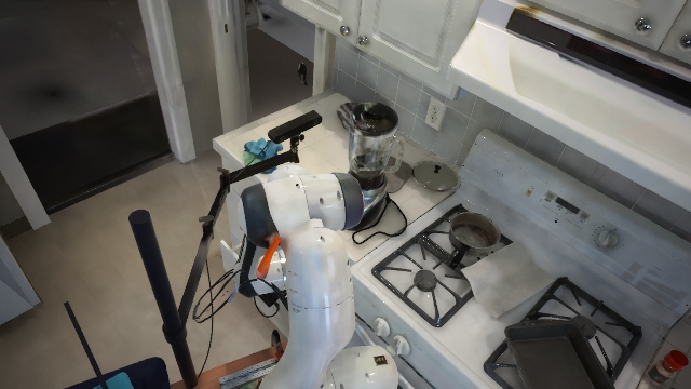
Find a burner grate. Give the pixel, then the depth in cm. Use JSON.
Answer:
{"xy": [411, 241], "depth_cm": 151.5}

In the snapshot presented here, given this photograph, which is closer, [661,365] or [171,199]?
[661,365]

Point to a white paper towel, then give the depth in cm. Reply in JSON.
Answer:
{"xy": [488, 281], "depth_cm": 141.8}

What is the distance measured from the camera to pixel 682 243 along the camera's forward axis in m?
1.247

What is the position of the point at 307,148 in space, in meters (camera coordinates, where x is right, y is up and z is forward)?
(-0.148, 0.177, 1.799)

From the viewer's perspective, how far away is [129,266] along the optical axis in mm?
2424

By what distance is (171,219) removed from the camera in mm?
2675

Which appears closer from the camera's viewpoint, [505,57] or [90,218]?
[505,57]

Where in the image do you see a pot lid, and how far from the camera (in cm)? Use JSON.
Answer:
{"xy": [448, 179], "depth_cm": 170.3}

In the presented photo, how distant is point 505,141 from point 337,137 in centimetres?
65.7

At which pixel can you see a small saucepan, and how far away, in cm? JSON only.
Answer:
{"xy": [472, 233], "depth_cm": 153.6}

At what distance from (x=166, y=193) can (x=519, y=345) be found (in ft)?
7.354

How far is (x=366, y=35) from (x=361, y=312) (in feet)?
2.754

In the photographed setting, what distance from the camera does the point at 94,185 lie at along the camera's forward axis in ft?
9.211

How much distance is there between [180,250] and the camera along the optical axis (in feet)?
8.296

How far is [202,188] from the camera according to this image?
113.33 inches

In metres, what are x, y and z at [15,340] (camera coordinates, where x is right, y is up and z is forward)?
(-1.477, -0.655, 2.088)

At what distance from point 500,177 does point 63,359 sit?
198.2 cm

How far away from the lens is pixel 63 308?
7.287ft

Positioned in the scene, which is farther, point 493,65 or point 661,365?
point 661,365

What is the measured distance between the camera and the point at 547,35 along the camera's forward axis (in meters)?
1.001
